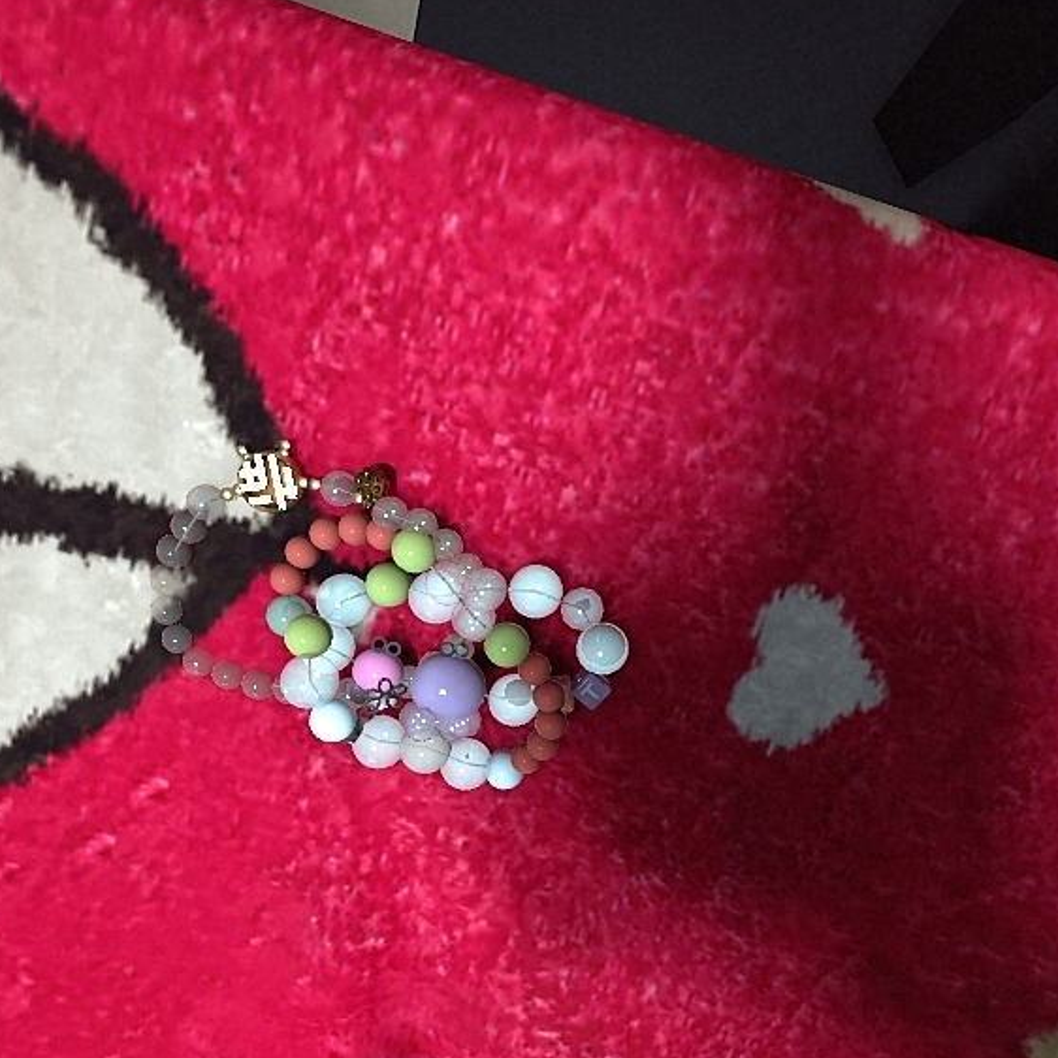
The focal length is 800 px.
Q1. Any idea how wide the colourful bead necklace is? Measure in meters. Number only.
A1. 0.038

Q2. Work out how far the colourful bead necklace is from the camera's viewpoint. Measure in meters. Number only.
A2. 0.142

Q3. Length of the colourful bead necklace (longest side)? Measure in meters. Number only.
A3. 0.062

